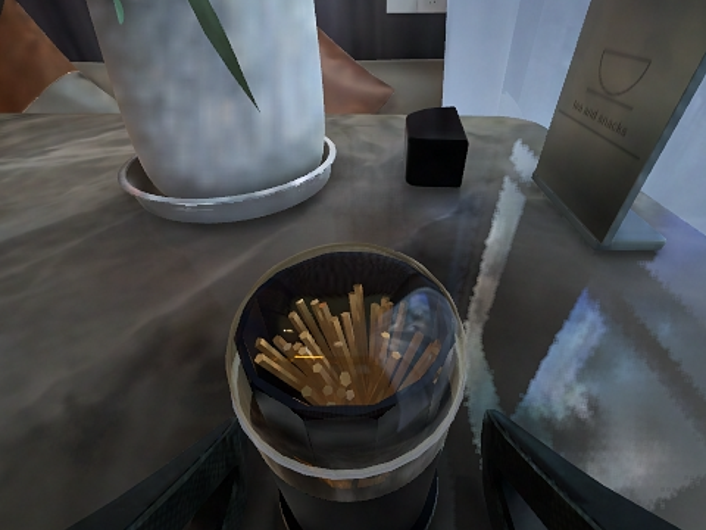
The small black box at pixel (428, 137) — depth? about 0.237 m
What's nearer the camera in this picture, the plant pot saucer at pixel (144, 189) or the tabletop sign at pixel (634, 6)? the tabletop sign
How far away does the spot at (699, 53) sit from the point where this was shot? about 0.124 m
